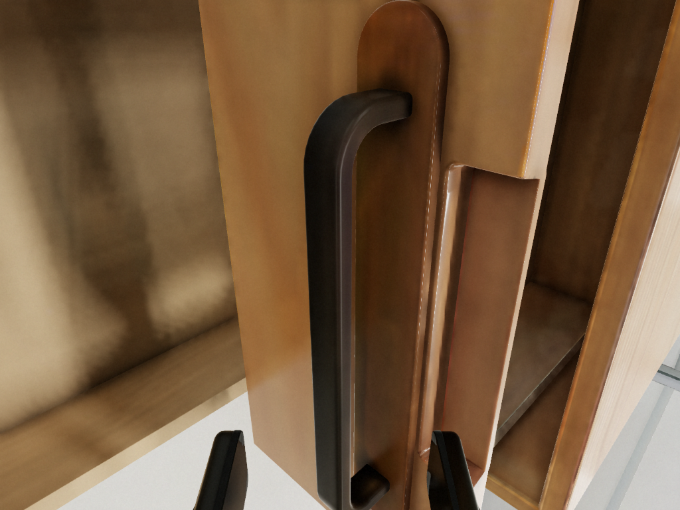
The planar move that aligns the end effector with the surface at (439, 102) is 2.8 centimeters right and 8.5 centimeters up.
The fingertips would draw even with the surface at (28, 420) after a forward move of 12.9 centimeters.
From the fingertips, the distance to the surface at (205, 192) comes to 25.2 centimeters.
For the fingers to line up with the surface at (28, 420), the hand should shift 19.4 centimeters left.
